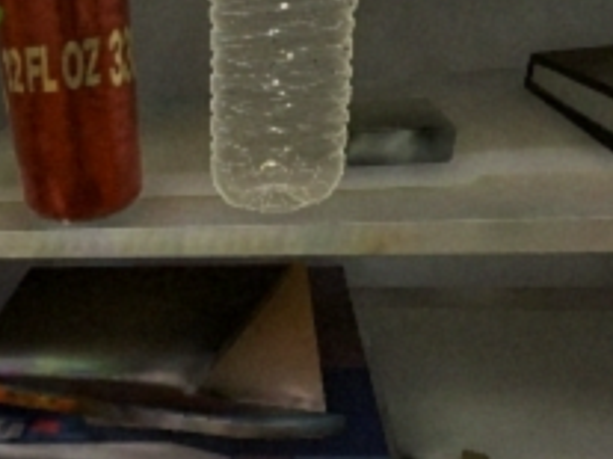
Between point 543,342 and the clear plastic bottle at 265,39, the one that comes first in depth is the clear plastic bottle at 265,39.
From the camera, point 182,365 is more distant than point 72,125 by 0.10 meters.
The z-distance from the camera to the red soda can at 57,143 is 0.27 meters.
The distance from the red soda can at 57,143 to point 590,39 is 0.43 meters.
